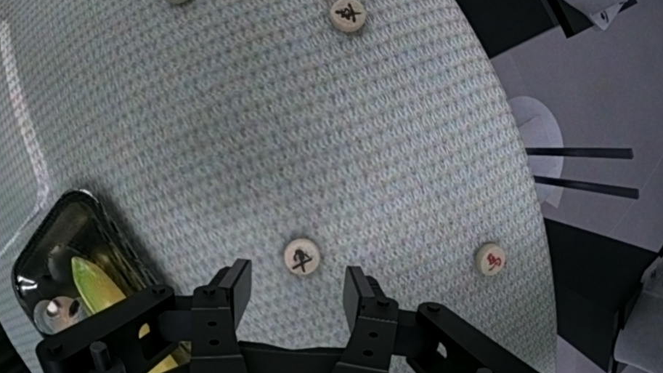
Euclidean distance, fingertips → pixel (78, 301)? No need to be exact. Tell me briefly. Answer: Looks like 8 inches.
Left or right of the claw is pixel (592, 3)? Tell me briefly. Answer: Right for pixel (592, 3).
What's the image-vertical offset of pixel (592, 3) from the gripper's line in the wrist camera? No need to be exact. Tell me briefly. Answer: A correction of 8 inches up.
